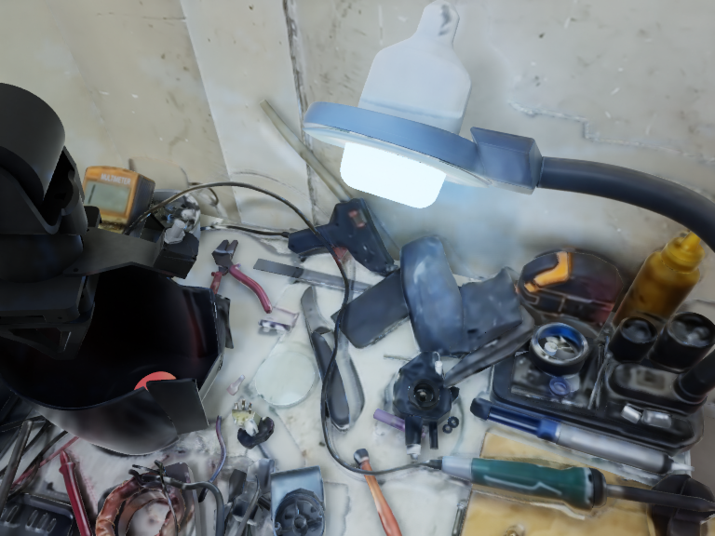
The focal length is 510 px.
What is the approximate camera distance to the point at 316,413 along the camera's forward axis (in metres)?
0.486

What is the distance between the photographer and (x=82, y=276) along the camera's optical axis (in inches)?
13.39

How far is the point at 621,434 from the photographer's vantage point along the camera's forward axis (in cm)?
44.0

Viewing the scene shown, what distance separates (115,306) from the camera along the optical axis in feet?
1.573

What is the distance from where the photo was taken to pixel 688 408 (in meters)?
0.435

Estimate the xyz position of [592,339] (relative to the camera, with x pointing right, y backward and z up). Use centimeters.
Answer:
(23.5, -50.5, -7.1)

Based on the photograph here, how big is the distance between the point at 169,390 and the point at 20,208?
0.165m

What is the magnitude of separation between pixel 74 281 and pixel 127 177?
25.7 centimetres

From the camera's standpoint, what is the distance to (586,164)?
1.035 ft

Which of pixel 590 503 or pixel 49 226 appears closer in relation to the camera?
pixel 49 226

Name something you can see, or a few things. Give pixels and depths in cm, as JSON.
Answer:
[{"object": "magnifier desk lamp", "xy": [421, 125], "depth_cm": 28.9}, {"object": "round spoked housing", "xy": [296, 515], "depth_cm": 40.0}, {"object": "motor stator", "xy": [131, 497], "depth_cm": 41.4}, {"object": "folding knife", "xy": [307, 302], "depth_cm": 57.5}]

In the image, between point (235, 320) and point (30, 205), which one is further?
point (235, 320)

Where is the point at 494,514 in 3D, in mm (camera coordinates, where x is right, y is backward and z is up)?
(112, -410, -200)

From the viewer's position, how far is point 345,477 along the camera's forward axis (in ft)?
1.455

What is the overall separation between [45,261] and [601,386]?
1.523 ft

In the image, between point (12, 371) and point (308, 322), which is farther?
point (308, 322)

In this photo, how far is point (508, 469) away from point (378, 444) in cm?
11.7

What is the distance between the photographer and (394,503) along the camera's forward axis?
42.7 cm
